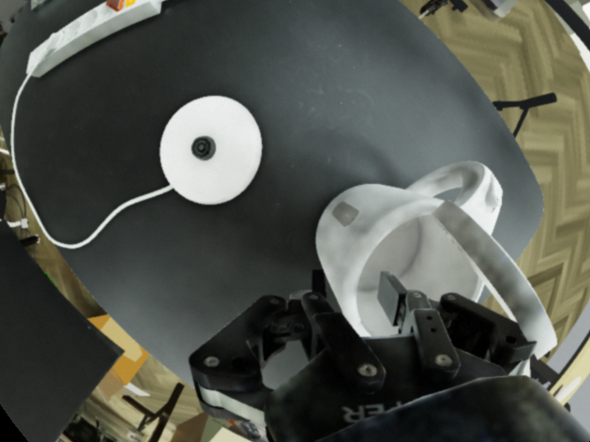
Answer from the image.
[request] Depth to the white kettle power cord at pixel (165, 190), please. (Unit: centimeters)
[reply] It's 30.0cm away.
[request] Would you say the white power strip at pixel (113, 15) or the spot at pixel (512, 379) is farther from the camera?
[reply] The more distant is the white power strip at pixel (113, 15).
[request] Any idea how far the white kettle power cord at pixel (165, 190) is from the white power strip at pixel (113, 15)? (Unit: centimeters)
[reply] Just about 29.1cm.
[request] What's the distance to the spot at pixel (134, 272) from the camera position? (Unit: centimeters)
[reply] The depth is 33.2cm.
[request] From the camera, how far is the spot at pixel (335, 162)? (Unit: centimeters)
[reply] The camera is 29.8cm from the spot at pixel (335, 162).
